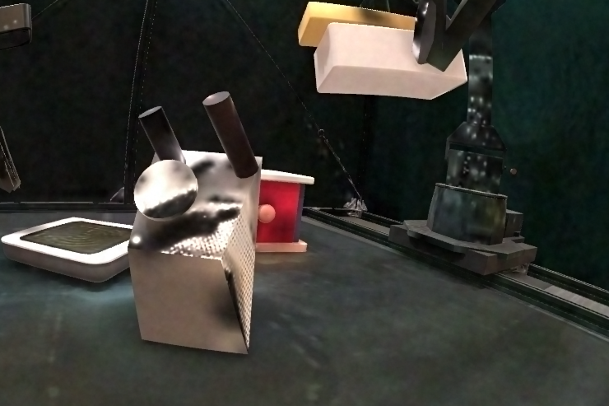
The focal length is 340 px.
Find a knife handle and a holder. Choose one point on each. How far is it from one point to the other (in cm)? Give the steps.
Knife handle: pixel (223, 127), depth ≈ 18.0 cm
Holder: pixel (216, 223), depth ≈ 19.0 cm
Gap across the image ≈ 5.4 cm
Depth gap = 19.0 - 18.0 = 1.0 cm
Straight-line distance = √(gap across the image² + depth gap²) = √(5.4² + 1.0²) = 5.5 cm
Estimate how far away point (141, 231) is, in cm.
18.3
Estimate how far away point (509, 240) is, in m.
0.472
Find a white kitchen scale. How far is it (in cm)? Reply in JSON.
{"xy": [83, 237], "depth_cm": 32.9}
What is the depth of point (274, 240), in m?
0.476
